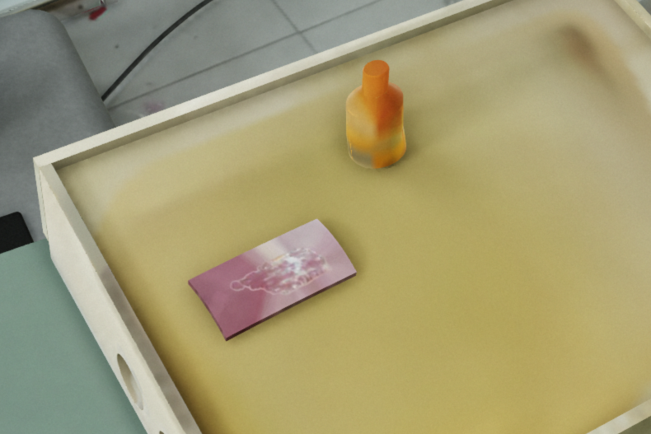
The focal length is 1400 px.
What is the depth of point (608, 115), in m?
0.674
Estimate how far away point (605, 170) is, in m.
0.653
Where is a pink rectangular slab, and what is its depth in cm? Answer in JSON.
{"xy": [300, 266], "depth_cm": 59.4}
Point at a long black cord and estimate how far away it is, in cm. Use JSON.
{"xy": [185, 17], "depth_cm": 185.9}
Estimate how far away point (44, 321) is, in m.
0.642
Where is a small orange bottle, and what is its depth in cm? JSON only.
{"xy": [384, 119], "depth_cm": 60.8}
